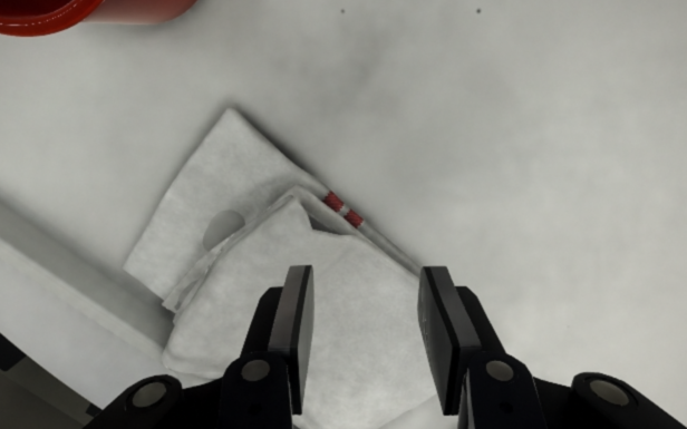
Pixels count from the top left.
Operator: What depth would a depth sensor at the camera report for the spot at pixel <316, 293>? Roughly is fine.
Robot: 23 centimeters.
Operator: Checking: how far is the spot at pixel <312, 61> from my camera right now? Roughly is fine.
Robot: 20 centimeters.
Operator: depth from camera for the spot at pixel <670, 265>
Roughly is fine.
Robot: 22 centimeters.
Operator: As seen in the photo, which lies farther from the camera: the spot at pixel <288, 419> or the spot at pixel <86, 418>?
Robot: The spot at pixel <86, 418>.
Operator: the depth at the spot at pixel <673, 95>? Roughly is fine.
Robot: 19 centimeters.
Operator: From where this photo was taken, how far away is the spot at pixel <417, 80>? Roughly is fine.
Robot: 20 centimeters.
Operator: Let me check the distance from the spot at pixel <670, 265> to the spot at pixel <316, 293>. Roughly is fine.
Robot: 20 centimeters.
